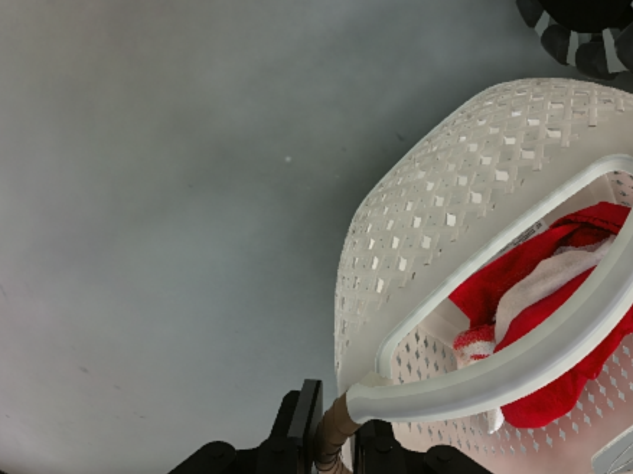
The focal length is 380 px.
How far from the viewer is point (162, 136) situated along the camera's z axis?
23.9cm

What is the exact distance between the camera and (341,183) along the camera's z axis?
263 millimetres

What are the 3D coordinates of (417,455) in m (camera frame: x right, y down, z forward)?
(0.031, 0.070, 0.103)

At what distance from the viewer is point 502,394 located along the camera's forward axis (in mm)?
65

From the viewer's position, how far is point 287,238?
0.936 ft

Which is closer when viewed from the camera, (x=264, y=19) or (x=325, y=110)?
(x=264, y=19)

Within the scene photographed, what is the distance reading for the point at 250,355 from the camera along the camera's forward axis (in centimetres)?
35.3

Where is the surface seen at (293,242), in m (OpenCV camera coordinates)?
(-0.018, 0.004, 0.288)

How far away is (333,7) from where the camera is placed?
201 mm

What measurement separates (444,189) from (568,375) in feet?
0.622

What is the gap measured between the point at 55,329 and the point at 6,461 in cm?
70.0

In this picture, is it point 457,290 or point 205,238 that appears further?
point 205,238

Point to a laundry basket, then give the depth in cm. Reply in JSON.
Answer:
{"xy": [551, 172], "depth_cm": 10.0}

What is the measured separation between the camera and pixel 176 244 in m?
0.284

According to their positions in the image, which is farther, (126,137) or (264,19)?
(126,137)

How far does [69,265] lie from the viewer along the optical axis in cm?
29.2

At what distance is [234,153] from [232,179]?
0.063 feet

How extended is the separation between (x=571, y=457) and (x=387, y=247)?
0.892 feet
